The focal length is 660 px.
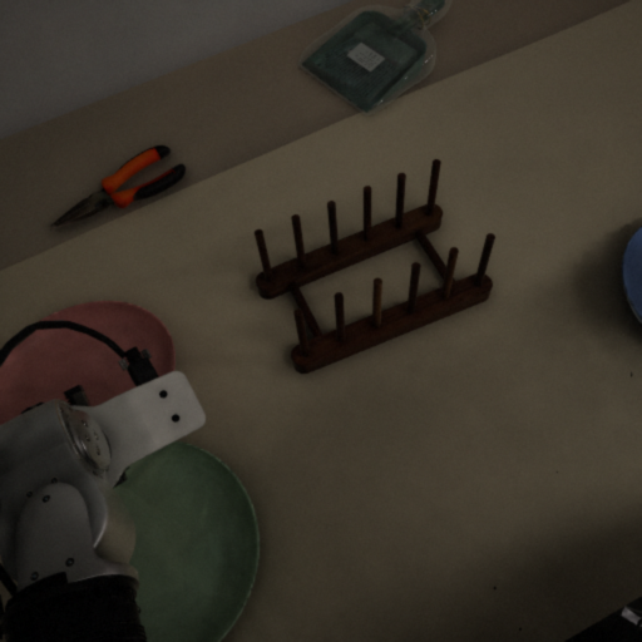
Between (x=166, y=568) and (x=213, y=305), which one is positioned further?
(x=213, y=305)

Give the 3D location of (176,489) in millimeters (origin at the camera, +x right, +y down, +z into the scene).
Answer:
(-129, 150, 585)

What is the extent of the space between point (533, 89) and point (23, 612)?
0.777 m

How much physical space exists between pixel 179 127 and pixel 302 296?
30.8 cm

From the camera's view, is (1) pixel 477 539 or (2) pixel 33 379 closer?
(1) pixel 477 539

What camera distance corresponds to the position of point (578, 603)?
1.728ft

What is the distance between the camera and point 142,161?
0.776 metres

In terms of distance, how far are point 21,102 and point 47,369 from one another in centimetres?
37.7

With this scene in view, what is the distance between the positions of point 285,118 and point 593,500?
555 millimetres

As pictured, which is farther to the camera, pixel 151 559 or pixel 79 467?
pixel 151 559

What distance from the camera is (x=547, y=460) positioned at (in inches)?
23.05

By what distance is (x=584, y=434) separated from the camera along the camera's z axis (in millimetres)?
595

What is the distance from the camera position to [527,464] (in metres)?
0.585

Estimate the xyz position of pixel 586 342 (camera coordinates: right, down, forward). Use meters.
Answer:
(0.259, 0.021, 0.641)

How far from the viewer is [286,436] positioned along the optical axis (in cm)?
61.0

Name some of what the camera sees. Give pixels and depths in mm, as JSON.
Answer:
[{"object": "green dustpan", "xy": [357, 67], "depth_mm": 823}, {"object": "wooden dish rack", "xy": [374, 325], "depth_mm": 637}]

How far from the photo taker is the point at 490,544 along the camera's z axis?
55.3 centimetres

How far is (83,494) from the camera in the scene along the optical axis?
346mm
